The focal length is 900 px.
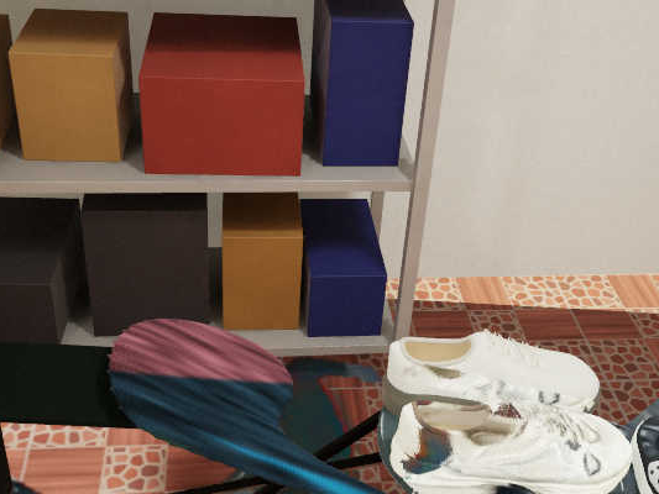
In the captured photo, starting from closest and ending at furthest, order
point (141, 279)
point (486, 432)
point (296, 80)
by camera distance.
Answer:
point (486, 432), point (296, 80), point (141, 279)

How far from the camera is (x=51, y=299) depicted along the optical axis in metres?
1.847

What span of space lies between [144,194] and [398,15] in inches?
24.79

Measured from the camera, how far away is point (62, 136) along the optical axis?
171.3 centimetres

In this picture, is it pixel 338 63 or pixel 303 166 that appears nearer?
pixel 338 63

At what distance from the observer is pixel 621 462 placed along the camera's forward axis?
1.206 metres

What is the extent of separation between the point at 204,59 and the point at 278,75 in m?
0.151

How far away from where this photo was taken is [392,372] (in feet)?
4.275

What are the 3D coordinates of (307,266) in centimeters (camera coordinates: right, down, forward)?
(-4.9, 4.2, 198.8)

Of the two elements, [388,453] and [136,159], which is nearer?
[388,453]

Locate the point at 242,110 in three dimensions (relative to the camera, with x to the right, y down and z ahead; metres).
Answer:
(-0.159, -0.251, 1.662)

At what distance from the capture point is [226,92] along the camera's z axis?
1.639m

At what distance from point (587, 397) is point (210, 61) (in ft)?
2.979

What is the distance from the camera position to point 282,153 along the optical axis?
171.8cm

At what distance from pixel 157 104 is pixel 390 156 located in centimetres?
46.3

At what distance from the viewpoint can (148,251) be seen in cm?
185.4

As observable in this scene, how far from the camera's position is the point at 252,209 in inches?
77.28

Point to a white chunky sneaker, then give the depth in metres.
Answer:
[522, 445], 1.172 metres
